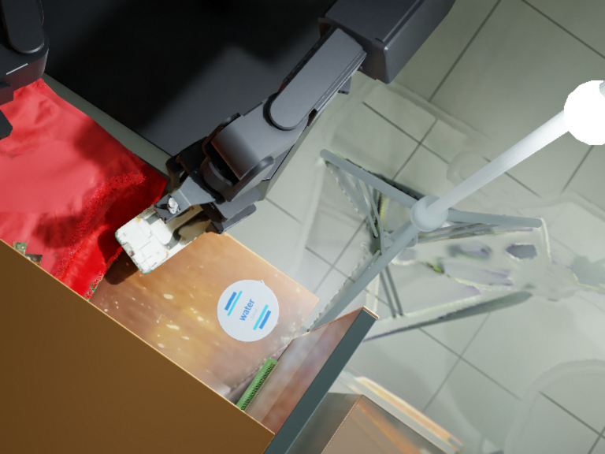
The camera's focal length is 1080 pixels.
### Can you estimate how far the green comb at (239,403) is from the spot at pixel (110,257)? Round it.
0.3 metres.

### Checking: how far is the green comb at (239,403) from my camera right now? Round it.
1.5 metres.

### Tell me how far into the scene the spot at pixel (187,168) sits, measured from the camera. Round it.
1.3 metres.

